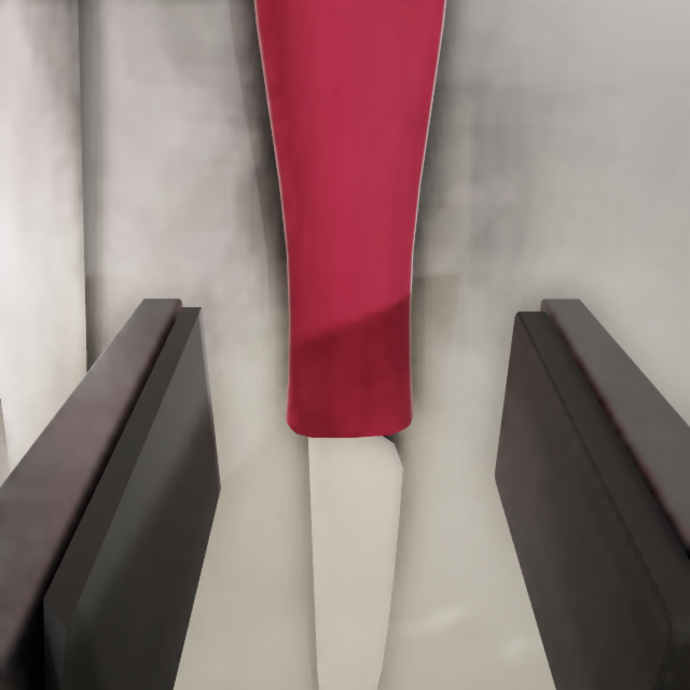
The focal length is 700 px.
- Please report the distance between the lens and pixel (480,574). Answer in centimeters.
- The camera is 12.1 centimeters from pixel (480,574).
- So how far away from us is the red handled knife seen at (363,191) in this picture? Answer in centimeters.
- I'd say 7.8 centimeters.
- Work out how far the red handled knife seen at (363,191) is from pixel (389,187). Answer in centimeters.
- It comes to 0.3 centimeters.
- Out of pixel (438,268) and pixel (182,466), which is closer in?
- It's pixel (182,466).
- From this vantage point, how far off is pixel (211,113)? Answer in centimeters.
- It's roughly 8.1 centimeters from the lens.
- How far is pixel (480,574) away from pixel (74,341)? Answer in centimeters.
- It's about 7.7 centimeters.
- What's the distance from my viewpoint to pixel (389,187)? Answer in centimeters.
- Depth: 7.8 centimeters.
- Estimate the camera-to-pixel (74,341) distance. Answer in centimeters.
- Somewhere near 9.4 centimeters.
